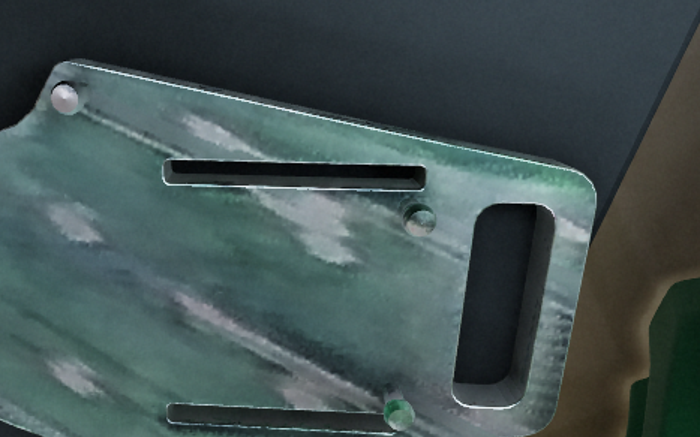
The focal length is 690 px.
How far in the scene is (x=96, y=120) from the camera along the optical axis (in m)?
0.256

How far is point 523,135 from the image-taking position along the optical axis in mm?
300

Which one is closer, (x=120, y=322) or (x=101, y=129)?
(x=101, y=129)

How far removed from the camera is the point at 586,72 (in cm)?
29.6

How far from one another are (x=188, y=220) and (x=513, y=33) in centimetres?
14.4

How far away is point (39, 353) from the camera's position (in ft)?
0.912

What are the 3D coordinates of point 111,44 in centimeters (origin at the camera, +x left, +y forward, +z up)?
(9.6, 27.2, 7.1)

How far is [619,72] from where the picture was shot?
0.298 meters

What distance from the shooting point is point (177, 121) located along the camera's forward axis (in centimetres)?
26.0

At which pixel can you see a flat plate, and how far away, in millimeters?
(273,318), 285 millimeters

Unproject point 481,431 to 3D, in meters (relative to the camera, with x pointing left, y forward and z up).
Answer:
(-0.055, 0.308, -0.092)

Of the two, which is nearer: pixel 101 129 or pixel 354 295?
pixel 101 129

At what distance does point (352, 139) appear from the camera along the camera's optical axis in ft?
0.884

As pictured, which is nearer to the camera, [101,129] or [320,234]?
[101,129]

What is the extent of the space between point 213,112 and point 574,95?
142mm

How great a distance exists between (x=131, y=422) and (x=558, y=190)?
0.655 feet

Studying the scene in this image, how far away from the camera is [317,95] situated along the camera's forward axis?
0.287m

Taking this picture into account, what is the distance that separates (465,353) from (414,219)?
9.4 cm
